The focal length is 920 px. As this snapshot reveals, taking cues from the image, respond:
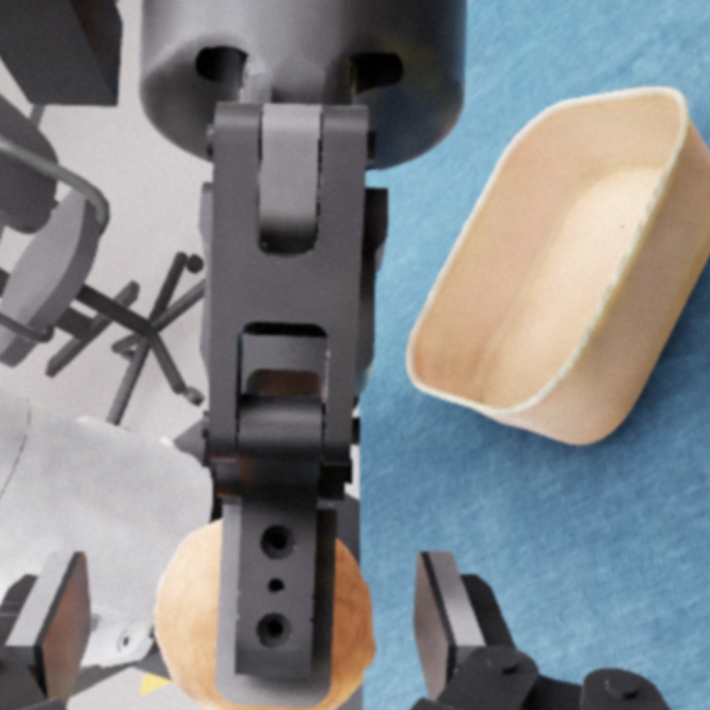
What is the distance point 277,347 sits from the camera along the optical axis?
0.590 feet

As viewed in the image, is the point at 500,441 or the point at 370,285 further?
the point at 500,441

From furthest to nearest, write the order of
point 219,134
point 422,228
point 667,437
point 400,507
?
point 422,228
point 400,507
point 667,437
point 219,134

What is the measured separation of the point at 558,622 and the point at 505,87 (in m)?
0.38

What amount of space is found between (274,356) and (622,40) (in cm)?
46.9

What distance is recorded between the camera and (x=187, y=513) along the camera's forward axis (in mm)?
635

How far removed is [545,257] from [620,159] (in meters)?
0.06

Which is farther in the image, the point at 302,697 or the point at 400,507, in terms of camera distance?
the point at 400,507

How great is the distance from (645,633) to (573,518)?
6.7 centimetres

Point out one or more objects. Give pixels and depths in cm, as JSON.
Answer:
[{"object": "beige open box", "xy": [550, 258], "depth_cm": 52.0}]

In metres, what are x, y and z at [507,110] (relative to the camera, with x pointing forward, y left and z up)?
(0.631, -0.099, 0.160)

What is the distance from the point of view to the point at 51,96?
256 mm

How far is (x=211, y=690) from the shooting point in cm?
18.2

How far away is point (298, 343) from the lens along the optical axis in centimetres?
18.0

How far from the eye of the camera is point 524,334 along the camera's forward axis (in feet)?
1.66

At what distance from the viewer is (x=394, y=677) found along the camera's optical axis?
45.9 cm

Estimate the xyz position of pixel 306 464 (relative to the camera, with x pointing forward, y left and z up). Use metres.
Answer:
(0.157, 0.008, -0.019)

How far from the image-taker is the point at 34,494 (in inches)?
22.73
